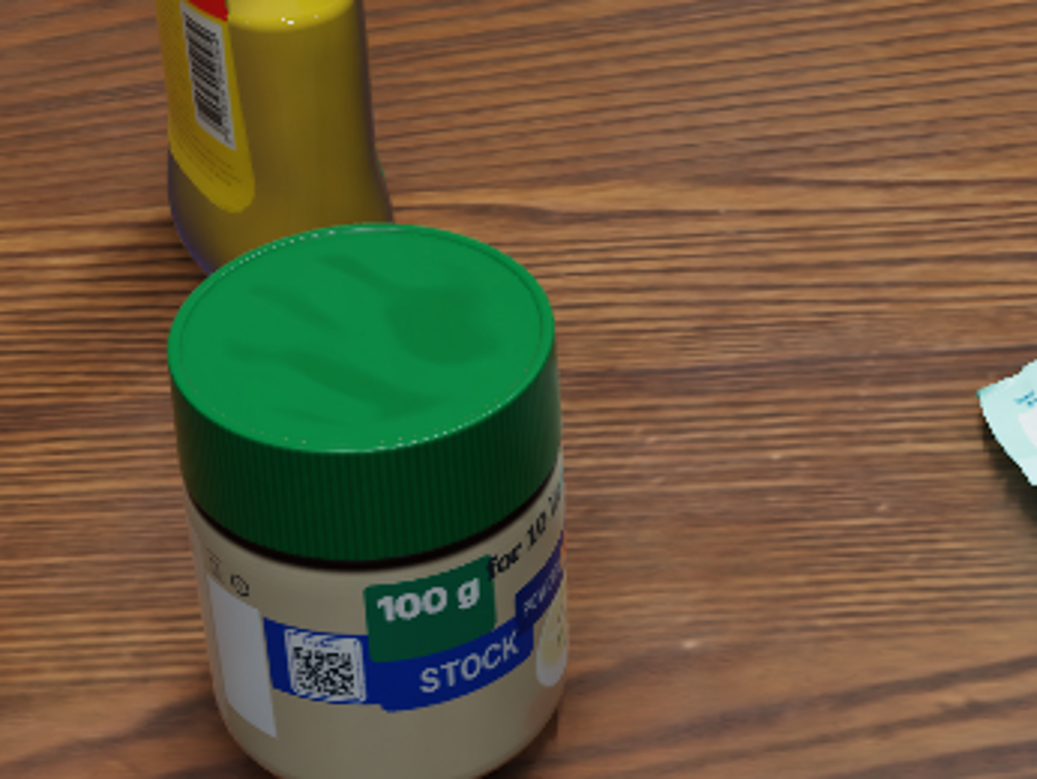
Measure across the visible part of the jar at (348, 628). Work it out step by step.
Physical size ≈ 6.4 cm
Opposite edges: (207, 640), (565, 612)
Size in pixels = √((565 − 207)² + (640 − 612)²) = 359 px
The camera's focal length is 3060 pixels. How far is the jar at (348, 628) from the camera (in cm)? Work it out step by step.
Depth = focal length × physical size ÷ size in pixels = 3060 × 6.4 ÷ 359 = 54.6 cm
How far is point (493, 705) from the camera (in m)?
0.55
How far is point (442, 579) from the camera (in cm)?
52.1
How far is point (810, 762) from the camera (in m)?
0.56
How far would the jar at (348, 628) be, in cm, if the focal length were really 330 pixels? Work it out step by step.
Depth = focal length × physical size ÷ size in pixels = 330 × 6.4 ÷ 359 = 5.9 cm
